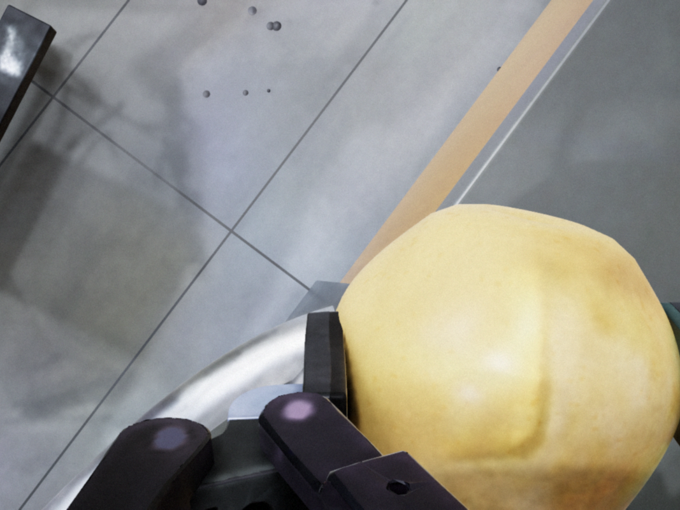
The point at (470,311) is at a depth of 13.7 cm.
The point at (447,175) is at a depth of 65.2 cm.
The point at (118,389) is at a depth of 108.9 cm.
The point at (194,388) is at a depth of 32.9 cm.
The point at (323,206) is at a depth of 111.4 cm.
